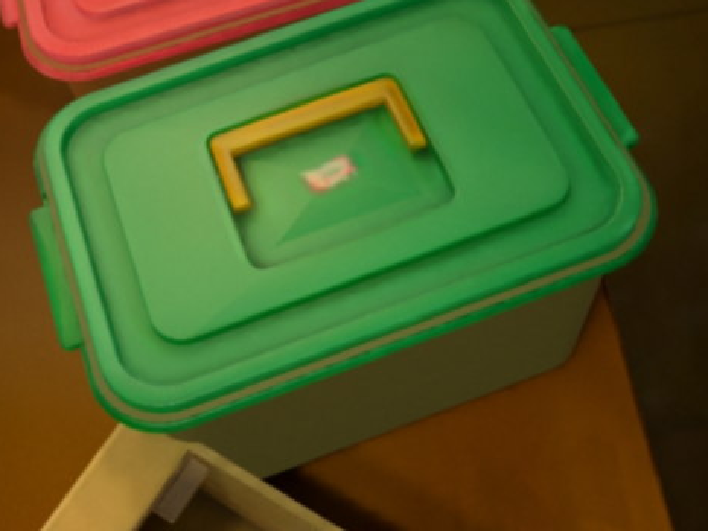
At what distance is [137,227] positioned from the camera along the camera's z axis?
598 mm

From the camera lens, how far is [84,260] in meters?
0.587

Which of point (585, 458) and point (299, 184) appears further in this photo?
point (585, 458)

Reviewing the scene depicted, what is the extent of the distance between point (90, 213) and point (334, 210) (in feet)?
0.487

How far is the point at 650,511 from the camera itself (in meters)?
0.717

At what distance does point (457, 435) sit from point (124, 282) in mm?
290

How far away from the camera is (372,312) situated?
1.863 feet

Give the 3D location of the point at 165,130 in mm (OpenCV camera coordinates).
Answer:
(-118, -85, 632)

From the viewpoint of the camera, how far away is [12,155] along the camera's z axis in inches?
35.61

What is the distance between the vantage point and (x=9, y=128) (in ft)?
3.018

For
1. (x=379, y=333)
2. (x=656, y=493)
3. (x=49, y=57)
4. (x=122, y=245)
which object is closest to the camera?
(x=379, y=333)

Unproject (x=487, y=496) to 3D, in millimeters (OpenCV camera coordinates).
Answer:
(95, 164, 729)

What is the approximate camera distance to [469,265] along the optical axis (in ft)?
1.895

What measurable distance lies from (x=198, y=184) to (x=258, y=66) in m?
0.100

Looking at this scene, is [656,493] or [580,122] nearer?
[580,122]

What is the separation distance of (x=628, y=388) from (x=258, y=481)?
30.3cm

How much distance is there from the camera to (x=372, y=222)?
1.974 feet
